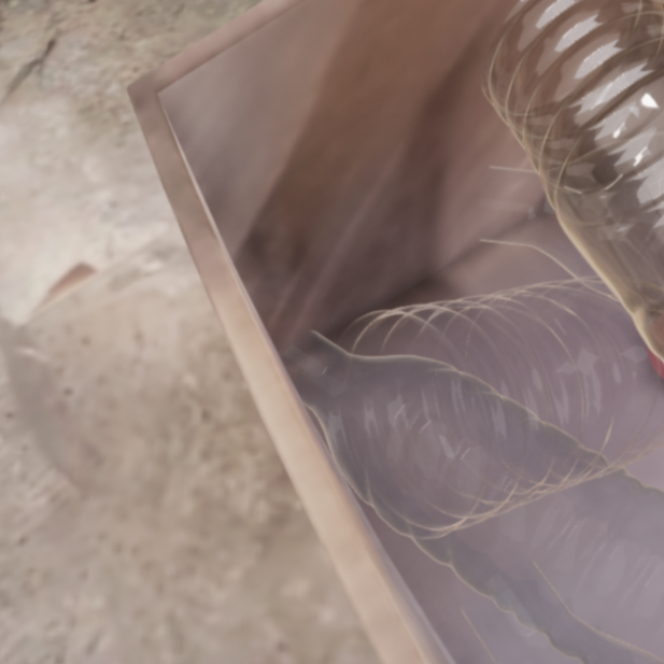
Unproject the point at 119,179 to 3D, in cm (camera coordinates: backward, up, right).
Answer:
(-42.4, 7.6, -10.6)

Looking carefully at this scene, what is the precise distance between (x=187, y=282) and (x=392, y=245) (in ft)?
0.364

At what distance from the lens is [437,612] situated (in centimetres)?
31.0

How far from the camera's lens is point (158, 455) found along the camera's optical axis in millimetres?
360

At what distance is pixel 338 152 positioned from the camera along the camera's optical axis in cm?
26.4

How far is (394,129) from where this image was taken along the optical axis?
0.270 meters

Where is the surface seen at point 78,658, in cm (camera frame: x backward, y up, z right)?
(-33.0, -12.8, -10.0)

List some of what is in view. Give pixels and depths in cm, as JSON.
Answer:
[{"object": "bottle", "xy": [540, 423], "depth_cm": 21.6}]

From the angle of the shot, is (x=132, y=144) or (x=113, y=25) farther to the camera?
(x=113, y=25)

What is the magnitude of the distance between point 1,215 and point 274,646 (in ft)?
0.839

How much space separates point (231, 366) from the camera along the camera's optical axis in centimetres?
37.1

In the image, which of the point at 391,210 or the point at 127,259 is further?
the point at 127,259

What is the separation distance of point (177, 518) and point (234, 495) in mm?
25

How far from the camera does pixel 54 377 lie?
0.385 metres

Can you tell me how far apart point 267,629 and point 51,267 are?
0.665 feet

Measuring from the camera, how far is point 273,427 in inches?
6.39

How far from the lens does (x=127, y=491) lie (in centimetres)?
35.6

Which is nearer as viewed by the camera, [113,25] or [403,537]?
[403,537]
